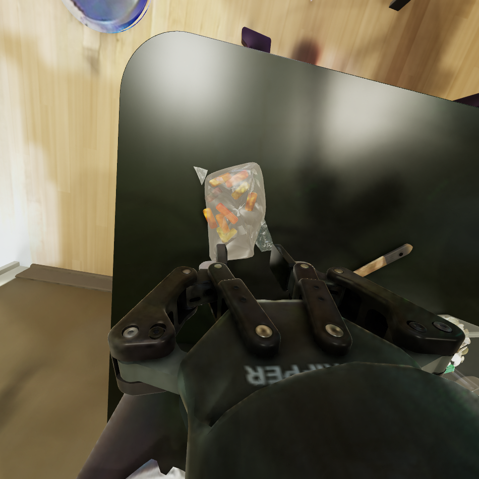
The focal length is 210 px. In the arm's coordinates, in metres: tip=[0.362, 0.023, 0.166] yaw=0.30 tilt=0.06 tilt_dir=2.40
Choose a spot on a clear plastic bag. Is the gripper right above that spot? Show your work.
Clear plastic bag: at (245, 191)
Spot straight below the gripper: (234, 221)
Offset right in the picture ≈ 0.012 m
Offset up in the picture ≈ 0.040 m
Picture right, in the arm's axes = (cos(yaw), sin(yaw)) = (cos(0.30), sin(0.30)) = (0.955, 0.296)
Picture up, in the arm's axes = (-sin(yaw), cos(yaw)) = (-0.296, 0.955)
Move = offset right × picture right + offset up × picture up = 0.012 × (0.955, 0.296) + 0.040 × (-0.296, 0.955) = (0.000, 0.042) m
Goal = tip + move = (0.362, 0.023) + (0.000, 0.042) = (0.362, 0.065) m
Distance to move = √(0.000² + 0.042²) = 0.042 m
Lined up (within 0.02 m)? 0.042 ≥ 0.02, so no
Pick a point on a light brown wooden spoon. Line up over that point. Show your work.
Light brown wooden spoon: at (394, 254)
Spot straight below the gripper: (234, 221)
Offset right in the picture ≈ 0.258 m
Offset up in the picture ≈ -0.055 m
Picture right, in the arm's axes = (cos(yaw), sin(yaw)) = (cos(0.30), sin(0.30)) = (0.955, 0.296)
Picture up, in the arm's axes = (-sin(yaw), cos(yaw)) = (-0.296, 0.955)
Move = offset right × picture right + offset up × picture up = 0.258 × (0.955, 0.296) + (-0.055) × (-0.296, 0.955) = (0.263, 0.024) m
Goal = tip + move = (0.362, 0.023) + (0.263, 0.024) = (0.625, 0.047) m
Distance to move = √(0.263² + 0.024²) = 0.264 m
Lined up before moving (within 0.02 m)? 0.264 ≥ 0.02, so no
